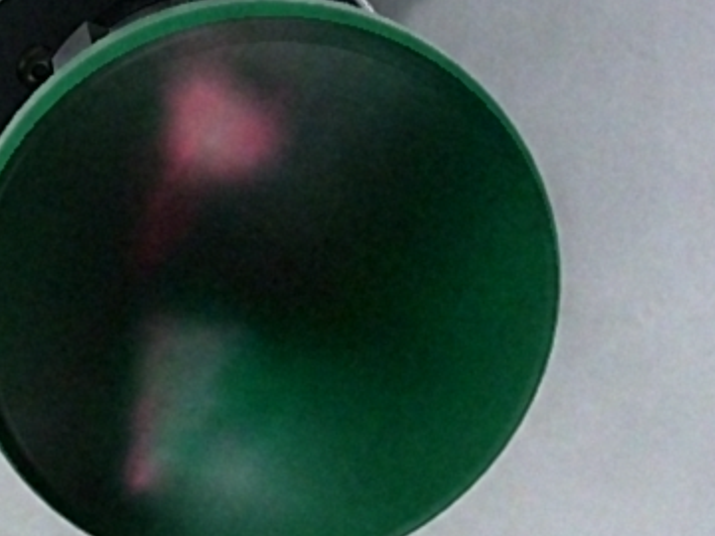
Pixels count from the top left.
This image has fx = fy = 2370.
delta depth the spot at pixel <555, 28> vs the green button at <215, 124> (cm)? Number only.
8.9
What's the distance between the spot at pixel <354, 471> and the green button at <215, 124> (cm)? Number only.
2.5
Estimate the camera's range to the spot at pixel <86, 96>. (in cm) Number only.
14.3
